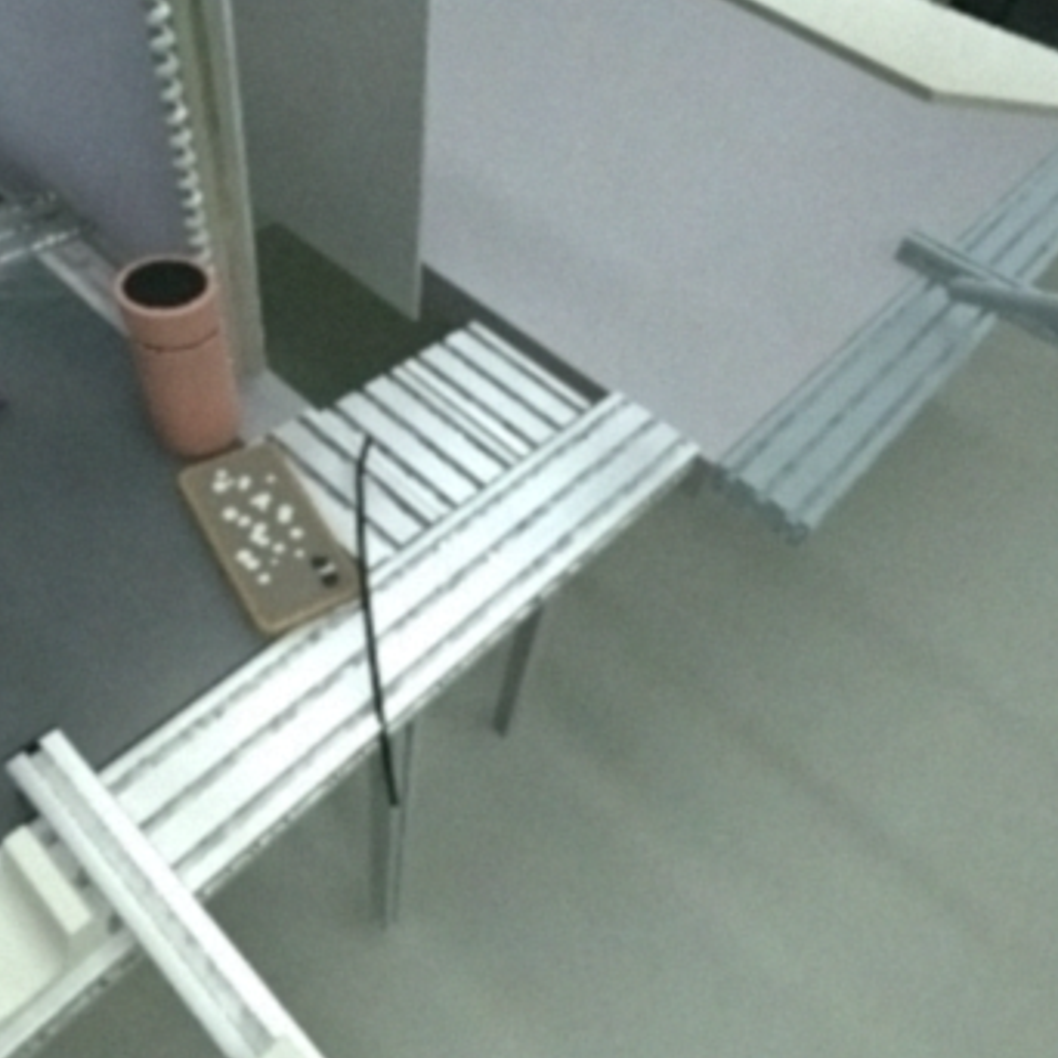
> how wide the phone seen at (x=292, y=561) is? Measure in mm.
72
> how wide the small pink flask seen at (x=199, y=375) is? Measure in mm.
59
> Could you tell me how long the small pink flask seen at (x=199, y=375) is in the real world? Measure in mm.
140
